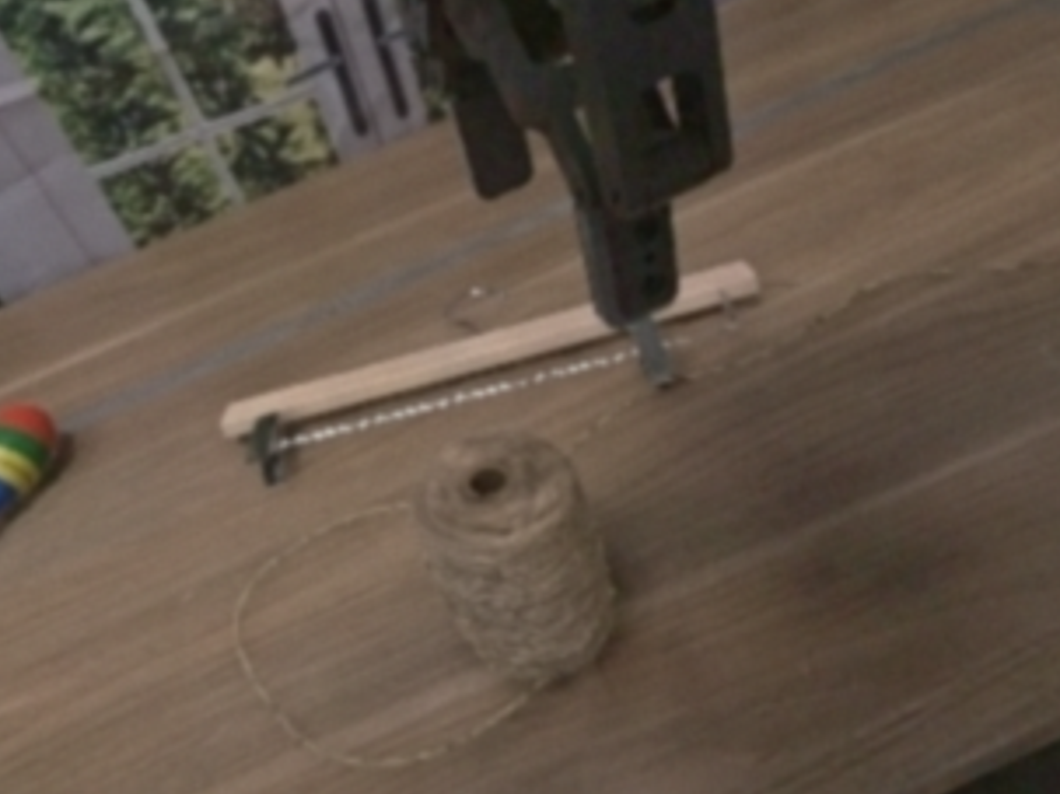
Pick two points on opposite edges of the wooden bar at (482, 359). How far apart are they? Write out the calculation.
True size ≈ 35.2 cm
Endpoints: (222, 430), (758, 285)
Size in pixels = √((758 − 222)² + (430 − 285)²) = 555 px
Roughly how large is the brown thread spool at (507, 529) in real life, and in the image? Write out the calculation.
True size ≈ 10.9 cm
Endpoints: (474, 430), (556, 674)
Size in pixels = √((556 − 474)² + (674 − 430)²) = 257 px
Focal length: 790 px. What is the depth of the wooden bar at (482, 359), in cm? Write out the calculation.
Distance = focal length × true size / size in pixels = 790 × 35.2 / 555 = 50.1 cm
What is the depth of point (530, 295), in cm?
56.6
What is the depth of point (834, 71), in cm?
67.4
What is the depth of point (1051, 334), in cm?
41.0
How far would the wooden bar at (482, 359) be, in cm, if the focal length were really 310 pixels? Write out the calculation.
Distance = focal length × true size / size in pixels = 310 × 35.2 / 555 = 19.7 cm
